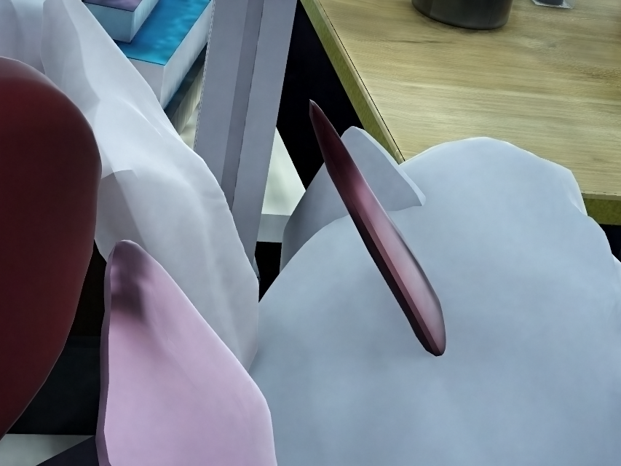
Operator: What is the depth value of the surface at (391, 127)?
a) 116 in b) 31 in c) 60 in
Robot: b)
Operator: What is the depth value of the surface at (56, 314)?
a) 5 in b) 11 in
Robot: b)
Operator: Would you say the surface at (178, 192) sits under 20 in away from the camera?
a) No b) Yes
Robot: b)
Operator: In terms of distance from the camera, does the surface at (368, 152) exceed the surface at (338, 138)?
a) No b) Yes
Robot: b)
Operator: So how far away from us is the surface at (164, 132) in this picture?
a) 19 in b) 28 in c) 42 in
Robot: a)
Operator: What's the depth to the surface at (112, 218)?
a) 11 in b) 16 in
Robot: b)
